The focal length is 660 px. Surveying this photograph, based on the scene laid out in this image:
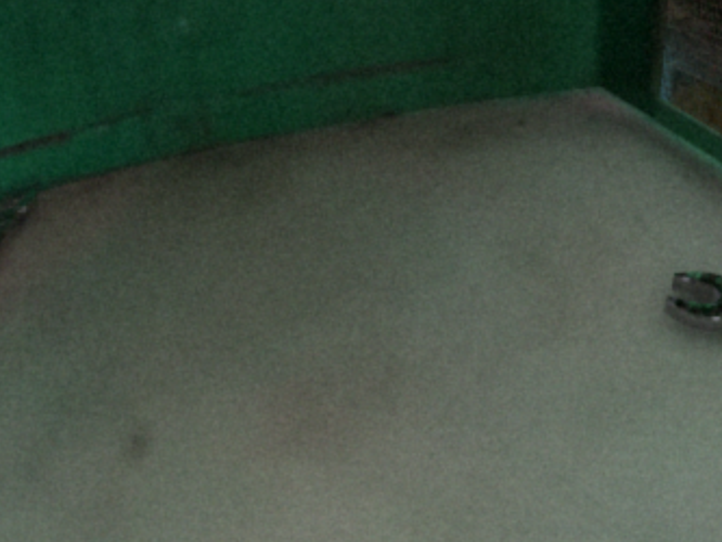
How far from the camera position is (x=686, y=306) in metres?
0.163

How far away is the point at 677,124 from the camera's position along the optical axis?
27.6 cm

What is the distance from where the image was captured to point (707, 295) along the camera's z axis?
6.79 inches

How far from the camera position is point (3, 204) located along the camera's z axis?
0.302m
